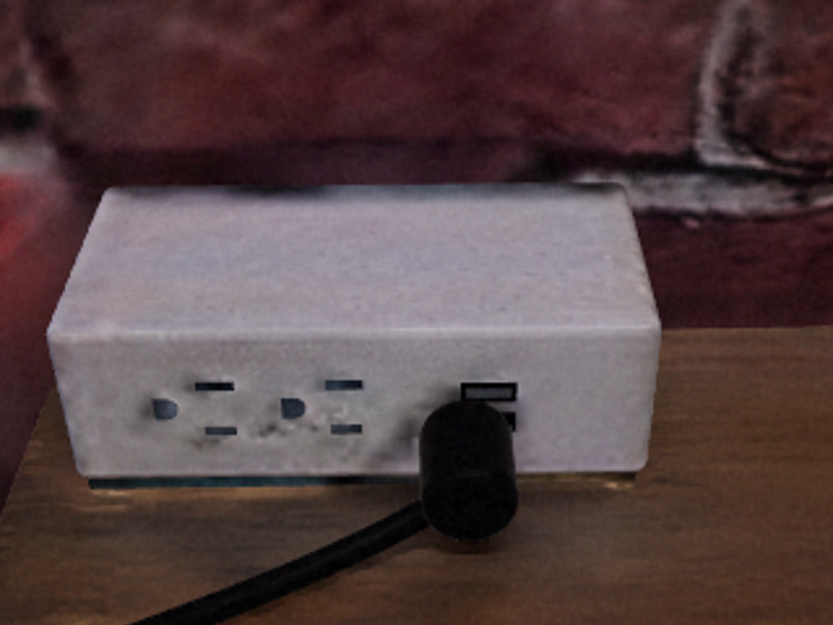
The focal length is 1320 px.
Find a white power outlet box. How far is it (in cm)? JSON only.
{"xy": [459, 287], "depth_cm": 30.7}
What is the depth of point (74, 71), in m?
0.35
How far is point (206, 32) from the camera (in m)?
0.34
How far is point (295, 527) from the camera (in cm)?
31.2
